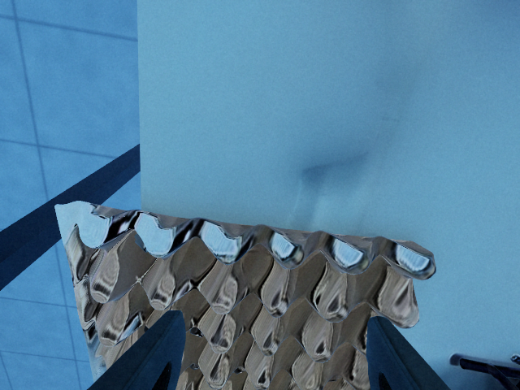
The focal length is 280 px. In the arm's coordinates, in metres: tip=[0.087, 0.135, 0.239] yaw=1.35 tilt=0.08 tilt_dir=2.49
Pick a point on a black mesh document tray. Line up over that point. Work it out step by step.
Black mesh document tray: at (464, 363)
Going straight down, the gripper lands at: (270, 170)
Error right in the picture ~ 0.219 m
Error up in the picture ~ -0.227 m
Picture right, in the arm's axes = (cos(yaw), sin(yaw)) = (cos(1.35), sin(1.35)) = (0.219, 0.976)
Picture up, in the arm's axes = (-sin(yaw), cos(yaw)) = (-0.976, 0.219)
Move = error right * picture right + error up * picture up = 0.219 * (0.219, 0.976) + (-0.227) * (-0.976, 0.219) = (0.270, 0.164) m
New position = tip + move = (0.087, 0.135) + (0.270, 0.164) = (0.357, 0.299) m
Distance to move = sqrt(0.270**2 + 0.164**2) = 0.316 m
Already lined up (within 0.02 m)? 0.316 >= 0.02, so no
